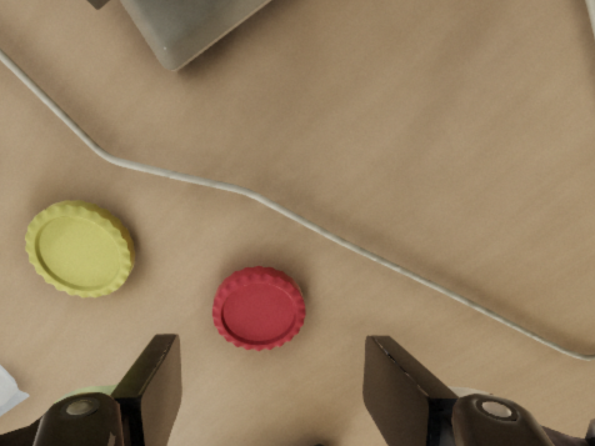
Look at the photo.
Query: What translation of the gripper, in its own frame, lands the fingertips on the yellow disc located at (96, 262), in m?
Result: left by 0.055 / up by 0.028 / forward by 0.010
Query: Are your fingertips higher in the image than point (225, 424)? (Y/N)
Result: Y.
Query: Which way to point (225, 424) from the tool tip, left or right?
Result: left
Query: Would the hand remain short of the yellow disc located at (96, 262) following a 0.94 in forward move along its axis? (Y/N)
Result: N.
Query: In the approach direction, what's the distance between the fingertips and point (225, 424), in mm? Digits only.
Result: 42
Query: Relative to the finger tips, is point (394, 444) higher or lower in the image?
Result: Lower.
